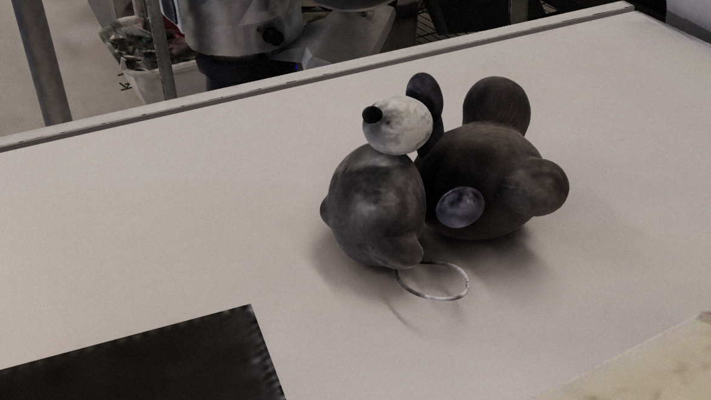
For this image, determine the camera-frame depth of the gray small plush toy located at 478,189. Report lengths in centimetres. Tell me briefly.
Estimated at 24.8 centimetres.
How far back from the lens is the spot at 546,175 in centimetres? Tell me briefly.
It's 23.8 centimetres away.
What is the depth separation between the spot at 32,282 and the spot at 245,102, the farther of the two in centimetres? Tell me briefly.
It's 9.6 centimetres farther away.
